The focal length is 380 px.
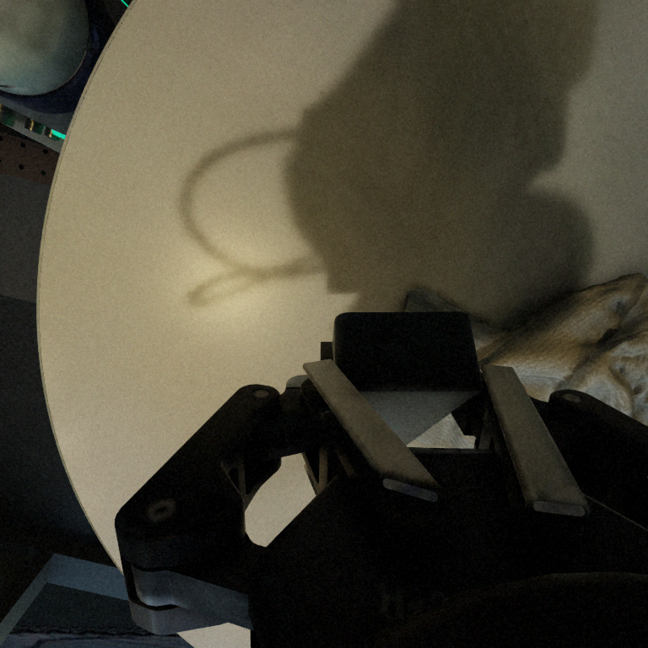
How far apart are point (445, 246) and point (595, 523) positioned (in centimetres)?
27.0

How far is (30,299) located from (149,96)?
0.376 metres

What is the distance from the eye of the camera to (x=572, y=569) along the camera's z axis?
6.6 centimetres

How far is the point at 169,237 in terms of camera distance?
0.304 meters

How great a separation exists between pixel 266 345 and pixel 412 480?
0.267 metres

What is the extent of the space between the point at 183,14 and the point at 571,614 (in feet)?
1.184

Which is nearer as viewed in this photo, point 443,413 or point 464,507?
point 464,507

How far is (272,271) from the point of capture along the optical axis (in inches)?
12.42

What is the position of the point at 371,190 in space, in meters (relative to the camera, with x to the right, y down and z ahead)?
(0.038, -0.107, 0.306)

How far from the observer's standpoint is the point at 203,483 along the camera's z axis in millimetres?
80

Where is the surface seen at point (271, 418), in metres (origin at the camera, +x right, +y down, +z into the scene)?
(-0.016, 0.028, 0.114)

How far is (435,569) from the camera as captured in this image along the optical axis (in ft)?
0.215

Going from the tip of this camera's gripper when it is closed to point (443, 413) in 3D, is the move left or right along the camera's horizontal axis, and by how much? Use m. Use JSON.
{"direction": "right", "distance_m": 0.020}

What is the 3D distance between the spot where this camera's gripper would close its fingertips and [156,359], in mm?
231

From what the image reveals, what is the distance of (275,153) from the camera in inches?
11.59

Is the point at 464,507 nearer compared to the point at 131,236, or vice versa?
the point at 464,507

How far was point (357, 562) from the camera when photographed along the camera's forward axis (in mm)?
67

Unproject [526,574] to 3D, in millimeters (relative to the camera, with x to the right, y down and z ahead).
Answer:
(35, 43, 65)

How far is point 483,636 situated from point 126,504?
0.067 metres

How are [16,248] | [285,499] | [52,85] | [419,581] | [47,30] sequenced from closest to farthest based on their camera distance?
[419,581]
[47,30]
[52,85]
[285,499]
[16,248]

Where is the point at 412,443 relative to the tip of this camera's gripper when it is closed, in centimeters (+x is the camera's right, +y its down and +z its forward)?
(5.6, 9.6, 19.0)

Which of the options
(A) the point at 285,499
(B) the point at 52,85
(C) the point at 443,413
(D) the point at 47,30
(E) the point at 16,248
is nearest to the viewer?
(C) the point at 443,413

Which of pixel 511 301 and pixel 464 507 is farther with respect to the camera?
pixel 511 301

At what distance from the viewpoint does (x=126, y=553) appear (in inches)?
2.80

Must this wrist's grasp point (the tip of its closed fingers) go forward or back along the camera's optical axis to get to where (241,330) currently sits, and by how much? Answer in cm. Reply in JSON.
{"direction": "forward", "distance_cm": 15.4}

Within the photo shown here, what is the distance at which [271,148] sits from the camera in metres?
0.294

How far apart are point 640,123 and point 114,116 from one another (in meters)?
0.412
